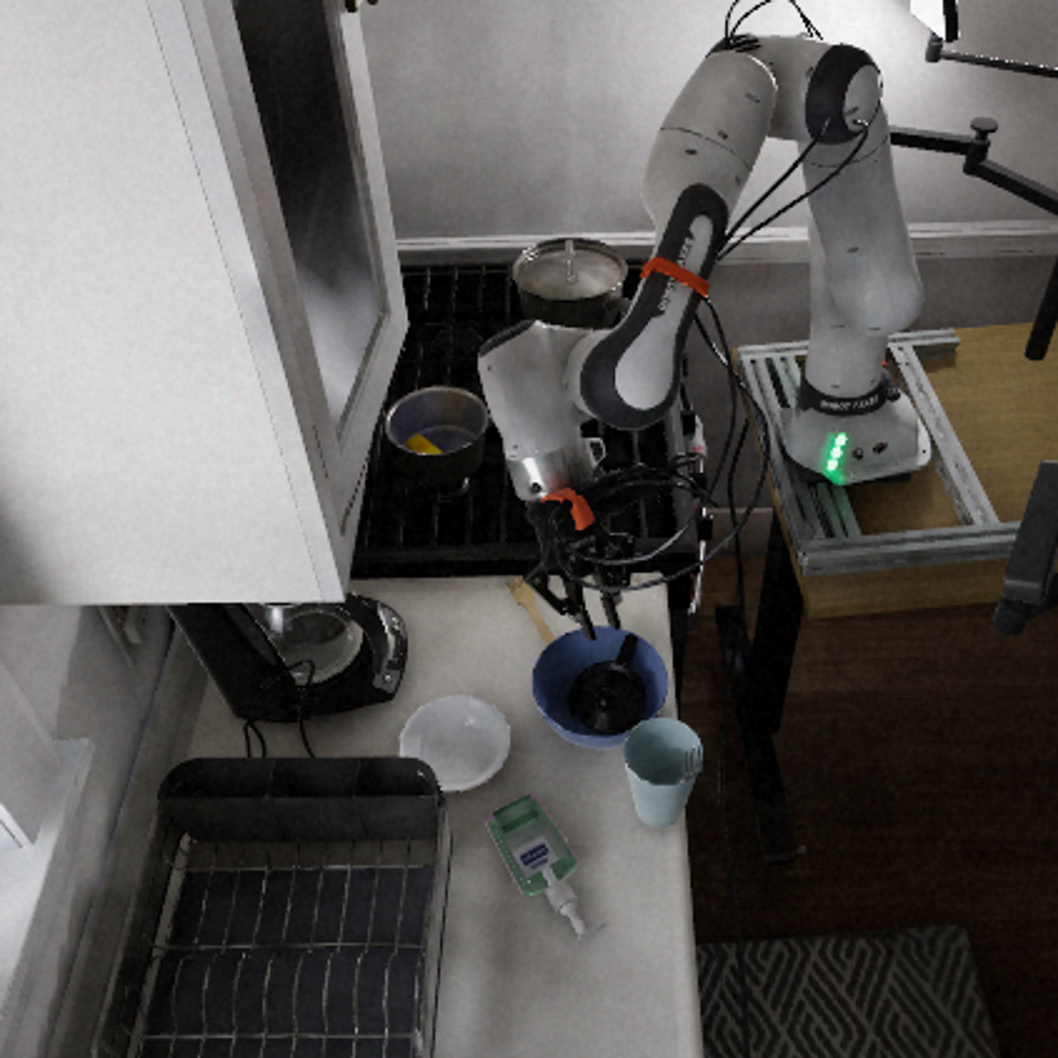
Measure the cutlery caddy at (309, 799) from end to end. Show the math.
Physical size ~ 29.8 cm
Edges: (162, 801), (437, 798)
Apparent size = sqrt((437 - 162)**2 + (801 - 798)**2) = 275 px
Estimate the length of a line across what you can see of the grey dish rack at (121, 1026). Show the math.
Physical size ~ 33.0 cm
Edges: (118, 949), (442, 949)
Apparent size = 442 - 118 = 324 px
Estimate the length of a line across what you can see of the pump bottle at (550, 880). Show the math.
Physical size ~ 17.7 cm
Edges: (508, 803), (584, 940)
Apparent size = sqrt((584 - 508)**2 + (940 - 803)**2) = 157 px
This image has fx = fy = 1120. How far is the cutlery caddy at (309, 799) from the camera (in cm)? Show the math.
Distance from the camera = focal length * physical size / apparent size = 1120 * 29.8 / 275 = 121.4 cm
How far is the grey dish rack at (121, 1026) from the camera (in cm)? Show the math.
Distance from the camera = focal length * physical size / apparent size = 1120 * 33.0 / 324 = 114.1 cm
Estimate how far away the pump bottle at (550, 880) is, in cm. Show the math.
Distance from the camera = focal length * physical size / apparent size = 1120 * 17.7 / 157 = 126.3 cm
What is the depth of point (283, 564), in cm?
93.9
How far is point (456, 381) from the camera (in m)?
1.966
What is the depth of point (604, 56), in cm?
192.3
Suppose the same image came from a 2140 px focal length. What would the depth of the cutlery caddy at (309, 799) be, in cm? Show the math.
Distance from the camera = focal length * physical size / apparent size = 2140 * 29.8 / 275 = 231.9 cm
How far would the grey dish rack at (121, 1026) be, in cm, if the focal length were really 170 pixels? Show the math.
Distance from the camera = focal length * physical size / apparent size = 170 * 33.0 / 324 = 17.3 cm
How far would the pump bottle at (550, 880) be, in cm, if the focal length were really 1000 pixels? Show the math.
Distance from the camera = focal length * physical size / apparent size = 1000 * 17.7 / 157 = 112.7 cm
